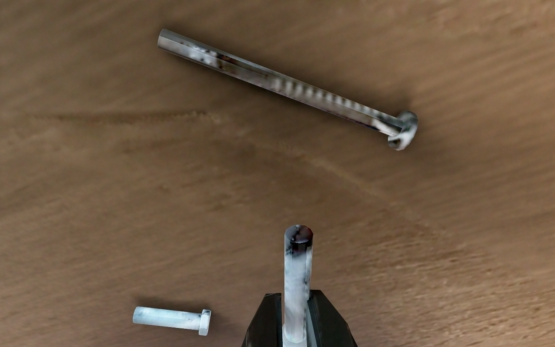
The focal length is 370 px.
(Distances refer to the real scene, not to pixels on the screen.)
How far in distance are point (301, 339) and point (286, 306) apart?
1.5 cm

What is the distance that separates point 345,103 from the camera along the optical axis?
11.2cm

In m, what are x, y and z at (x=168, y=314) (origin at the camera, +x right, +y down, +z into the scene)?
(-0.052, 0.068, 0.177)

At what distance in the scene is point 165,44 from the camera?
0.343 feet

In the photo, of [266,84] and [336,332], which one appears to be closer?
[336,332]

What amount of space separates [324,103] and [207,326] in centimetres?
12.4

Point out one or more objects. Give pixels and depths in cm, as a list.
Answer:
- long screw [217,61]: 10.6 cm

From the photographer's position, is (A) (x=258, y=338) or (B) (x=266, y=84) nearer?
(A) (x=258, y=338)

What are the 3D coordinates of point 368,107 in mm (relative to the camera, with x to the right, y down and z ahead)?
(29, -21, 114)

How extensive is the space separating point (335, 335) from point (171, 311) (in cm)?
11.5

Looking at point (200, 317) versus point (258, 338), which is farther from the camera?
point (200, 317)

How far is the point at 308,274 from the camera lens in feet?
0.330

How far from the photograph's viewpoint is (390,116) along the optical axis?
11.5cm

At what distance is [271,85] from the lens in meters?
0.109

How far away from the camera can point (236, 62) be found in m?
0.107

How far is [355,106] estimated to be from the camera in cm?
11.3

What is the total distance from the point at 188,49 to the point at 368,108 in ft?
0.186

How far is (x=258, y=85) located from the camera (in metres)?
0.111
